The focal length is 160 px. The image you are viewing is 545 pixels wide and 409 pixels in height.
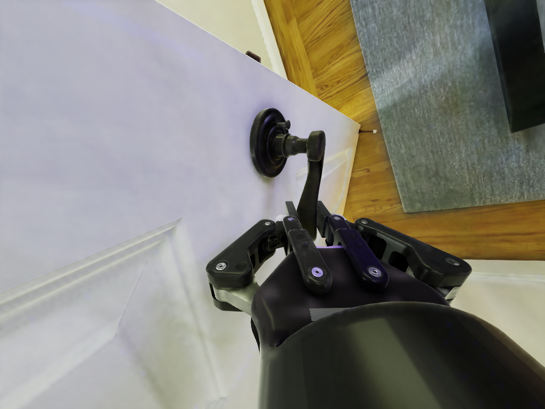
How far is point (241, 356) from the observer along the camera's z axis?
0.681 feet

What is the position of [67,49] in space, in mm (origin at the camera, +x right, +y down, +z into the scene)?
(-68, -52, 53)

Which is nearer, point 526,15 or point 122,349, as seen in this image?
point 122,349

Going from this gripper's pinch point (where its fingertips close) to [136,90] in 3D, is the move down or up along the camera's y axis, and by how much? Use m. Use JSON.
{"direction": "up", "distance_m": 0.055}

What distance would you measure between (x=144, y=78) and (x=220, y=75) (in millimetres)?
47

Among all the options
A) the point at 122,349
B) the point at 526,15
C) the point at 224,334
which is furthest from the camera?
the point at 526,15

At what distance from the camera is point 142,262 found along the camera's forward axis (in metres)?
0.094

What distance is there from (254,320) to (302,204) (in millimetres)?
106

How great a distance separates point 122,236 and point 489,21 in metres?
1.110

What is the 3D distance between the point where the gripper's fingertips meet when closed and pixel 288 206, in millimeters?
25

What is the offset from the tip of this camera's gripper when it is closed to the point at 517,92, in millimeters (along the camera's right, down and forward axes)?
(794, -382, 365)

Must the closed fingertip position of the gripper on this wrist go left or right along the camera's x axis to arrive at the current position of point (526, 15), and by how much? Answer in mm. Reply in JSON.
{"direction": "right", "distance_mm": 744}

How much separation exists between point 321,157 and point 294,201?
116 mm

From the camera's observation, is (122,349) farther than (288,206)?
No

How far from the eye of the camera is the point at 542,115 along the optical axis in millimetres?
531

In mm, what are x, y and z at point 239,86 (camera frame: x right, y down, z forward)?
(-24, -86, 115)

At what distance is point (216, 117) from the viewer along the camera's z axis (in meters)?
0.105

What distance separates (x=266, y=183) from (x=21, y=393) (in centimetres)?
17.1

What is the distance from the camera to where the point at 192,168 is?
98 mm

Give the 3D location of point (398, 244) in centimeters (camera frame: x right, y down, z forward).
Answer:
(7.7, 2.5, 9.7)

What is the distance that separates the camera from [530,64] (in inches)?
19.91

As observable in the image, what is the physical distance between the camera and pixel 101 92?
0.199 feet

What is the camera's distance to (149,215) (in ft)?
0.271

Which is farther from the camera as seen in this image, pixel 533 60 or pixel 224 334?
pixel 533 60

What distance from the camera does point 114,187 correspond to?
0.227 feet

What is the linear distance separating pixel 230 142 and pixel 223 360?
22.3 cm

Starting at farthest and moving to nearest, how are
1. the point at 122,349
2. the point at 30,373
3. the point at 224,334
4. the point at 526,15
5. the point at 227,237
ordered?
the point at 526,15
the point at 224,334
the point at 227,237
the point at 122,349
the point at 30,373
